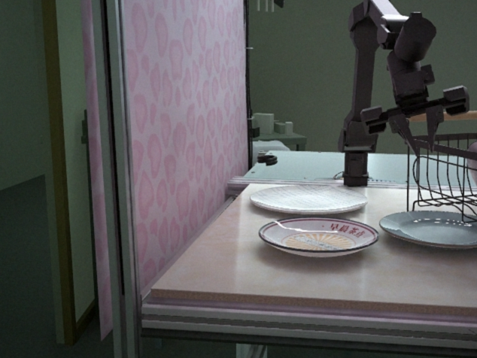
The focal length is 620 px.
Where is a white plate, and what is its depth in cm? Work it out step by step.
Location: (296, 241)
Edge pixels: (259, 236), (379, 236)
Size in pixels = 379 - 259 = 120 px
Physical size ≈ 19.6 cm
Depth = focal length * physical size / size in pixels = 620 * 19.6 / 120 = 101.3 cm
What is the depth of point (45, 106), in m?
2.140
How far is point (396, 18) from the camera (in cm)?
115.7
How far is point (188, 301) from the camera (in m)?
0.829
